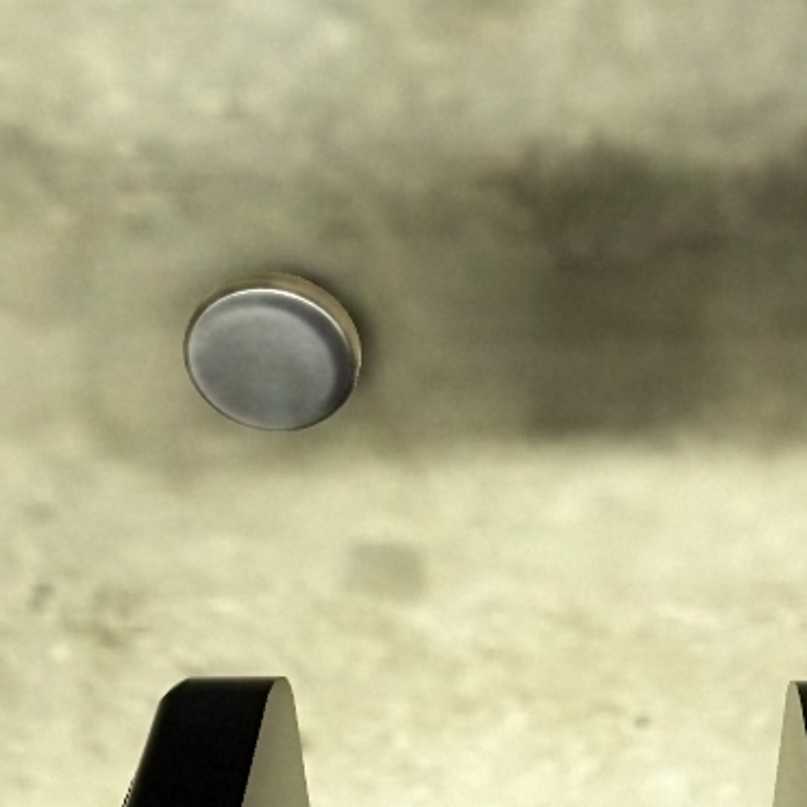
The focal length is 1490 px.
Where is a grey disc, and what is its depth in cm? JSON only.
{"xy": [288, 362], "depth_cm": 13.1}
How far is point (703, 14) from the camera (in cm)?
11.9
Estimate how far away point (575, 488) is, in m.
0.143
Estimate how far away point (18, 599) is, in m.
0.149
